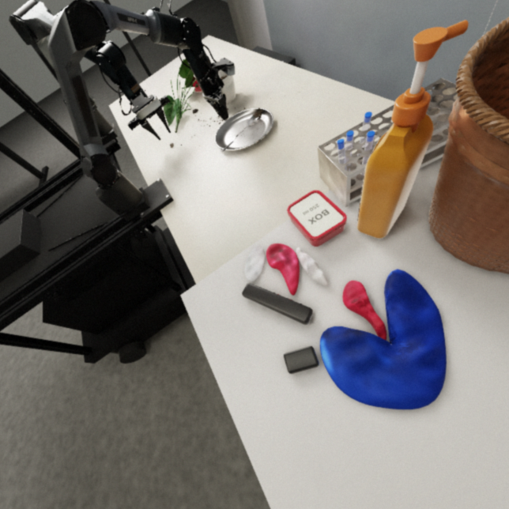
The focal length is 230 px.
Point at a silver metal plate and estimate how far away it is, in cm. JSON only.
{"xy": [236, 122], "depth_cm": 79.6}
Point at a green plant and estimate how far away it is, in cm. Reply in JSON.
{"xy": [174, 106], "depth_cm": 92.8}
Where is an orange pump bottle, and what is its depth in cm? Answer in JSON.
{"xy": [409, 111], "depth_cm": 26.6}
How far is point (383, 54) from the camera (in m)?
0.87
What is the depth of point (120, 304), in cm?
115.2
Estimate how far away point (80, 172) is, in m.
1.05
